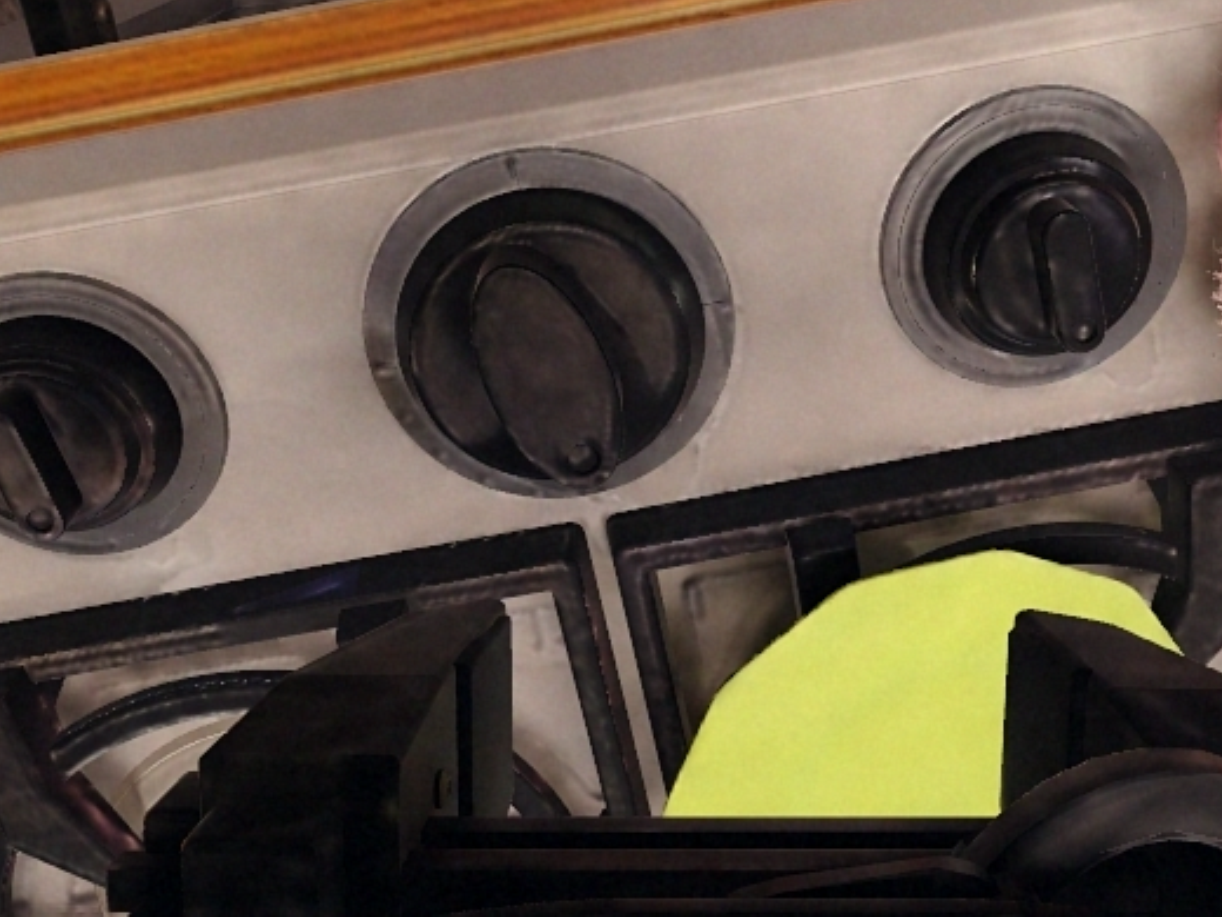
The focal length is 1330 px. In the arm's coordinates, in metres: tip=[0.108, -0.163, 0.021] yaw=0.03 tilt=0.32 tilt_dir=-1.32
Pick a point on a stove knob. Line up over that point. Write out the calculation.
Stove knob: at (83, 436)
Spot straight below the gripper: (699, 417)
Offset right in the image ≈ -0.094 m
Offset up in the image ≈ 0.006 m
Image right, in the arm's axes = (cos(yaw), sin(yaw)) = (cos(0.03), sin(0.03)) = (1.000, 0.030)
Image up, in the arm's axes = (-sin(yaw), cos(yaw)) = (-0.030, 1.000)
Move = offset right * image right + offset up * image up = -0.094 * (1.000, 0.030) + 0.006 * (-0.030, 1.000) = (-0.094, 0.003) m
Goal = tip + move = (0.108, -0.163) + (-0.094, 0.003) = (0.014, -0.160) m
Distance to move = sqrt((-0.094)^2 + 0.003^2) = 0.094 m
Lined up to begin with (within 0.02 m)? 0.094 >= 0.02, so no
